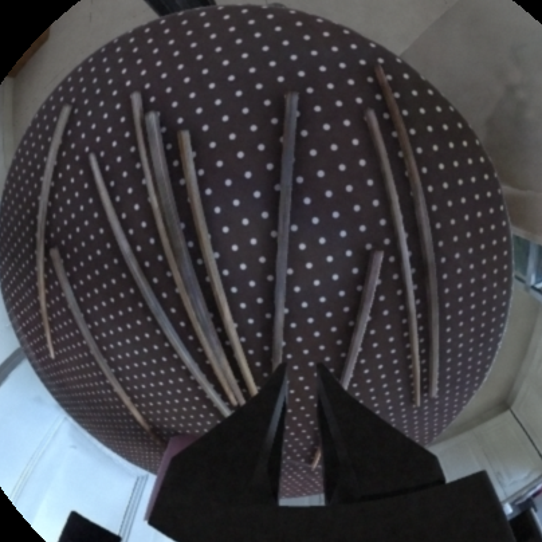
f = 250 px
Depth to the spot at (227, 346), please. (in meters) 0.168
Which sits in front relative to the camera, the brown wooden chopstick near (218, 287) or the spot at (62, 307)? brown wooden chopstick near (218, 287)
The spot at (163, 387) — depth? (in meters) 0.191
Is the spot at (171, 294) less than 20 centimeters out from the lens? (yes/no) yes
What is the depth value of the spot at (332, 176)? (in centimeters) 12.3
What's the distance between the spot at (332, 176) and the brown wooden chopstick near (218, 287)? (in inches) 3.6
